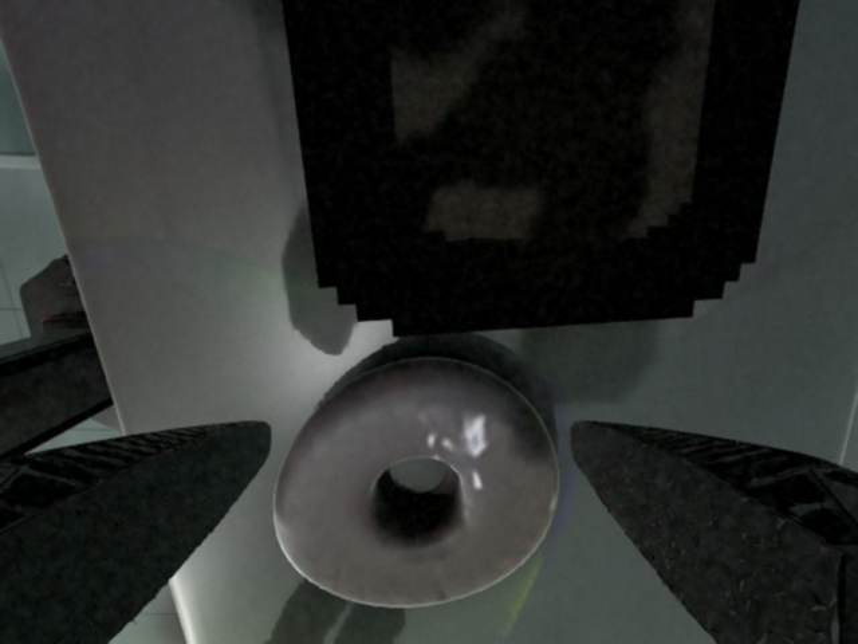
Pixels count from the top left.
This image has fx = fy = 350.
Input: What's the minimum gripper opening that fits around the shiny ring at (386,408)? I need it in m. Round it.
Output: 0.11 m
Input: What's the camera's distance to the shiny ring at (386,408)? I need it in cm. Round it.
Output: 13 cm
